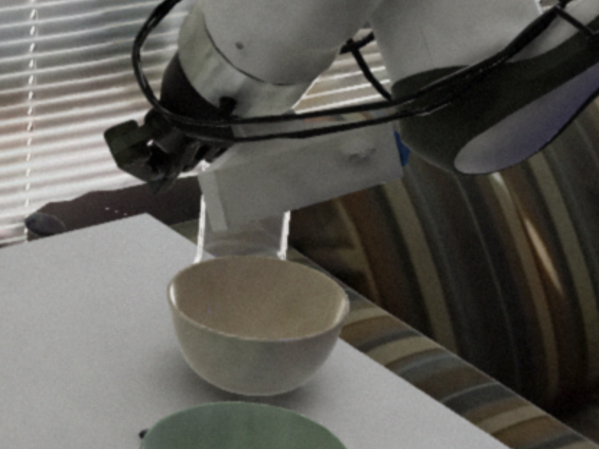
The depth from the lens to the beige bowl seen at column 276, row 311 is 1.5 m.
